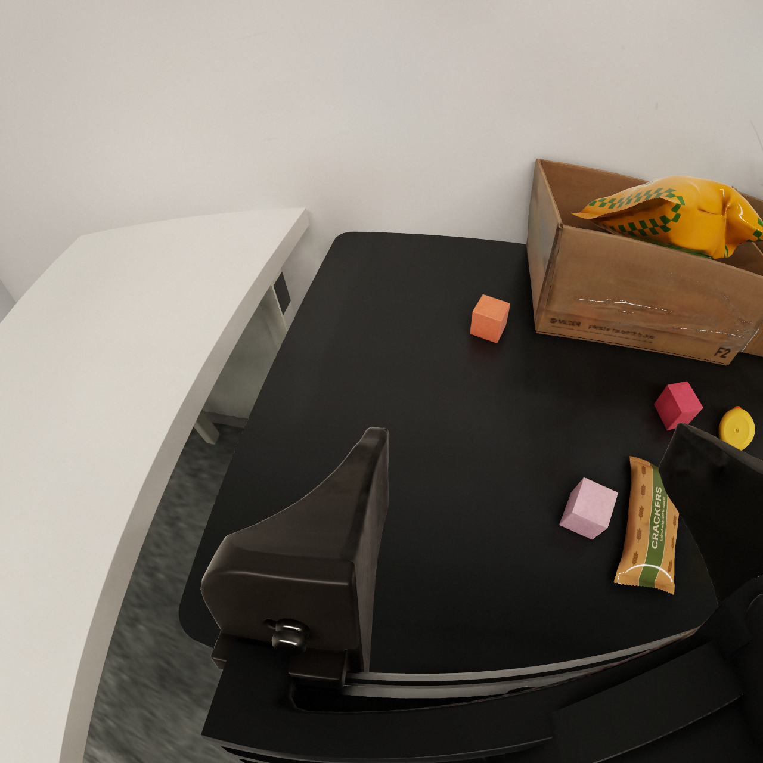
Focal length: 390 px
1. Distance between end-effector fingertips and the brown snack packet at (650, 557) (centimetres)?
25.3cm
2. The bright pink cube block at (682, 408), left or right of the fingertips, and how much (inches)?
Right: 9.7in
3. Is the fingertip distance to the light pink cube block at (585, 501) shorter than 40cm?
Yep
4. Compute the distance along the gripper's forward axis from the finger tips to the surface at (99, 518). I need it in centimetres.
8.4cm
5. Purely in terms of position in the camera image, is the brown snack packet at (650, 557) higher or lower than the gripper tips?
Lower
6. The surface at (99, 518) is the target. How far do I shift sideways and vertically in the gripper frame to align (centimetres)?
Left: 31.1cm; down: 15.5cm
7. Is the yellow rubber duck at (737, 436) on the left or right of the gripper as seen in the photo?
Right
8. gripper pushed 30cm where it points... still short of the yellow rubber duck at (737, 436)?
Nope
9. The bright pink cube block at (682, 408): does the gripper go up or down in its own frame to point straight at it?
Down
